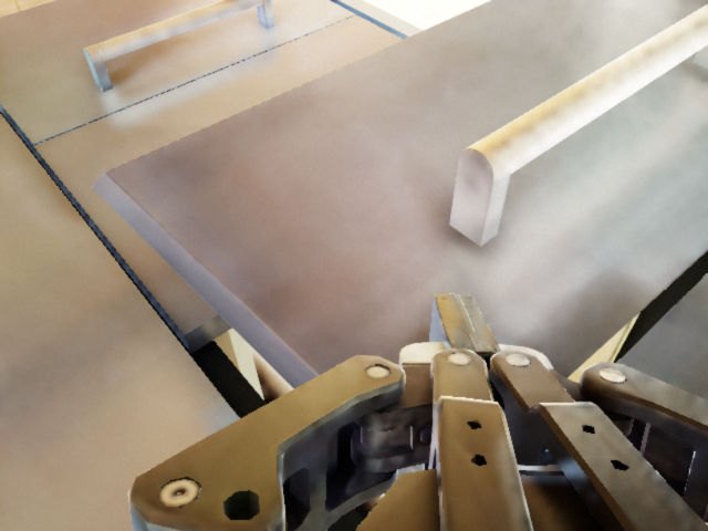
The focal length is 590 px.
In camera coordinates, pixel (x=292, y=35) has a depth of 0.536 metres.
Between pixel (x=549, y=77) and pixel (x=269, y=217), the one that comes first in depth is pixel (x=269, y=217).
The distance between the lens and pixel (x=58, y=436) is 0.273 metres.
Pixel (x=459, y=464) lies at roughly 0.088 metres from the camera.
